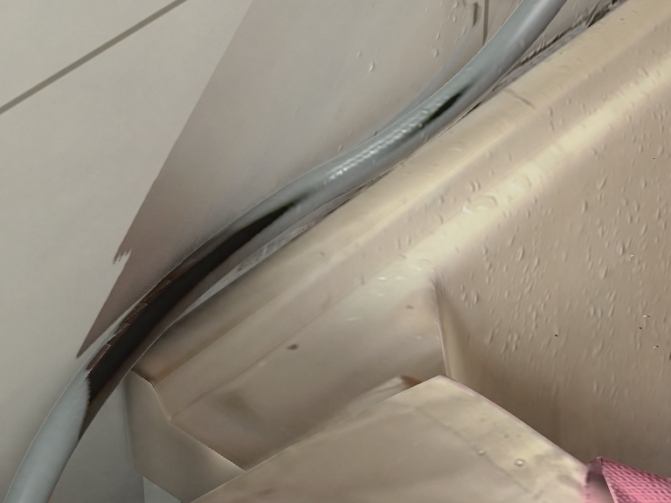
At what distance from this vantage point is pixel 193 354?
1012 mm

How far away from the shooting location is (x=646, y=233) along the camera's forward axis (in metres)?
1.21

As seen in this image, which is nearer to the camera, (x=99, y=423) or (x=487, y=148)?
(x=99, y=423)

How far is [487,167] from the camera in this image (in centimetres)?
111.6

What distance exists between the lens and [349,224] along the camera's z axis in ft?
3.52

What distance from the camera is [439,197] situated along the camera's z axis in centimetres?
109.8

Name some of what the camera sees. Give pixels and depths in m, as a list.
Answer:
- grey hose (508, 37): 1.084 m

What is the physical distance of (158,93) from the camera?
0.96 m

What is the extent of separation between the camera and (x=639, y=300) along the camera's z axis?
4.006ft

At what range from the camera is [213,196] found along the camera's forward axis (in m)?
1.02

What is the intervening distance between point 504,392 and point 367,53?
0.19m

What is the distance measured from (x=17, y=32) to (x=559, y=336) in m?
0.38

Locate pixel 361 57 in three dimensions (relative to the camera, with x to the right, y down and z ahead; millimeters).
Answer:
(11, -80, 1055)

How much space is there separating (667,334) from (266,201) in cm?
29.9

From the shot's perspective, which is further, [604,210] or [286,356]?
[604,210]

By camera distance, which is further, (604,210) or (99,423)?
(604,210)

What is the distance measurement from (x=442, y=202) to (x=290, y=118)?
0.10 m

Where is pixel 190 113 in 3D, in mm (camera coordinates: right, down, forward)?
(-56, -53, 981)
